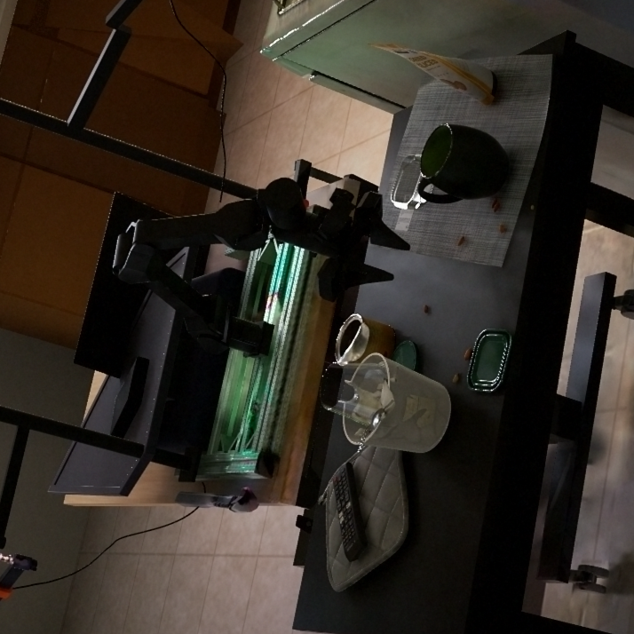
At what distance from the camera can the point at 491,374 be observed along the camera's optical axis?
84.68 inches

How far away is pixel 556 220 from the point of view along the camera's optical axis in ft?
7.241

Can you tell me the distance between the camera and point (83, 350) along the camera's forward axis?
309.6cm

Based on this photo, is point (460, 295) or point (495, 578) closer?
point (495, 578)

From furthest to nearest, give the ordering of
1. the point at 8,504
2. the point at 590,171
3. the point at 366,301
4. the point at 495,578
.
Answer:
1. the point at 8,504
2. the point at 366,301
3. the point at 590,171
4. the point at 495,578

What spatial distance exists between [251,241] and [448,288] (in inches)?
12.25

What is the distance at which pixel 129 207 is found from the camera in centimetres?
318.4

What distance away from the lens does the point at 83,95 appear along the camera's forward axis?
9.423 feet

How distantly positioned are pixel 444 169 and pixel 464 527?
20.36 inches

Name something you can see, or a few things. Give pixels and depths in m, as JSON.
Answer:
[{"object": "translucent jug", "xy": [415, 394], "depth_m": 2.179}, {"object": "green lid", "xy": [488, 355], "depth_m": 2.171}, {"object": "black remote", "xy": [352, 536], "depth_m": 2.294}]

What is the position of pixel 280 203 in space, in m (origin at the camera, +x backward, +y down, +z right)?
(-2.284, -0.169, -0.055)

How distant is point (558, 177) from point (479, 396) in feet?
1.118

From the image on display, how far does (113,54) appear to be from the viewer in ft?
9.227

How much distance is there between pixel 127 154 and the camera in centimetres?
297.3

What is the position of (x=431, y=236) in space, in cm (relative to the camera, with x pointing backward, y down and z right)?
(-242.6, -12.7, 18.2)

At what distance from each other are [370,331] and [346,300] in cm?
38.5

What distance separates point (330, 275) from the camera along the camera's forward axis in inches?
89.81

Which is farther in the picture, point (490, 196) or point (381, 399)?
point (490, 196)
